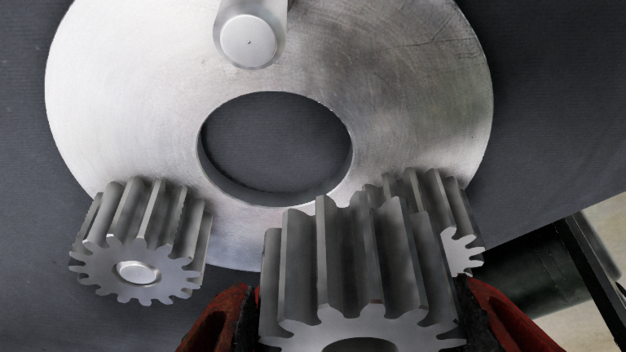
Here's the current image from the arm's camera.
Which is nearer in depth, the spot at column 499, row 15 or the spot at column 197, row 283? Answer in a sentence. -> The nearer one is the spot at column 499, row 15.
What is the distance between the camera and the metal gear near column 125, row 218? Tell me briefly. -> Looks like 132 millimetres.
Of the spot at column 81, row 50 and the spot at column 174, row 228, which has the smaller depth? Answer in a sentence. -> The spot at column 81, row 50 is closest.
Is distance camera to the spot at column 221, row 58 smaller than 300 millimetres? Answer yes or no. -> yes
